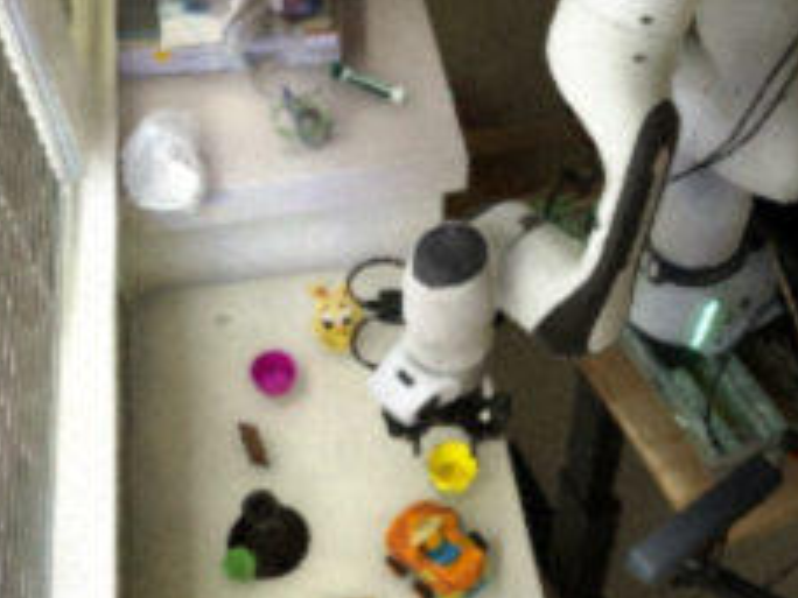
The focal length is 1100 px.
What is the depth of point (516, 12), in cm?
251.1
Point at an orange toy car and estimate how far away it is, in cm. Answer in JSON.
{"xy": [439, 540], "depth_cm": 121.3}
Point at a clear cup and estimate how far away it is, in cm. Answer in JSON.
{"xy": [292, 71], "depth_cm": 132.8}
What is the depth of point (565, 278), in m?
1.011
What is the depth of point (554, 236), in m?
1.046
